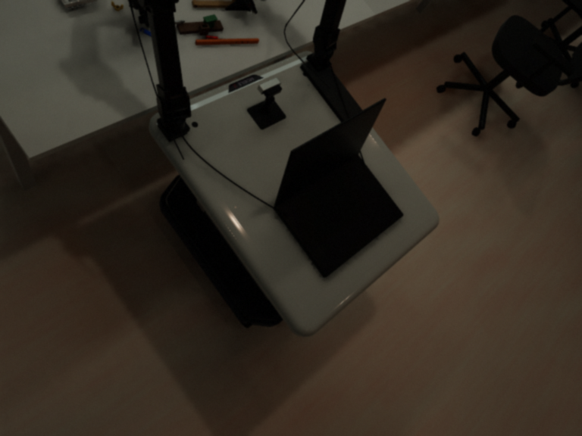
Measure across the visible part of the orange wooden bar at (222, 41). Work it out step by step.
Real size ≈ 22.4 cm
Edge pixels: (194, 42), (259, 40)
Apparent size = √((259 − 194)² + (42 − 40)²) = 65 px
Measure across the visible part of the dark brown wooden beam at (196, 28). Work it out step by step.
Real size ≈ 15.4 cm
Edge pixels: (178, 29), (223, 27)
Apparent size = √((223 − 178)² + (29 − 27)²) = 45 px
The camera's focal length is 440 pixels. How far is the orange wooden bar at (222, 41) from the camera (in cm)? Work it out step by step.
Distance from the camera = focal length × real size ÷ apparent size = 440 × 22.4 ÷ 65 = 151.6 cm
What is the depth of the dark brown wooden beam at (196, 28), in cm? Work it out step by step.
Distance from the camera = focal length × real size ÷ apparent size = 440 × 15.4 ÷ 45 = 150.6 cm
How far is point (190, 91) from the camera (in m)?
1.360
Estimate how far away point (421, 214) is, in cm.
151.9
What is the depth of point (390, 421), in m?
2.007
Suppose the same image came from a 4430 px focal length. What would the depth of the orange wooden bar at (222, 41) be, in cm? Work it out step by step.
Distance from the camera = focal length × real size ÷ apparent size = 4430 × 22.4 ÷ 65 = 1526.6 cm
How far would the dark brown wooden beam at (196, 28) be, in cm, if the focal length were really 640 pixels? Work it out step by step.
Distance from the camera = focal length × real size ÷ apparent size = 640 × 15.4 ÷ 45 = 219.0 cm
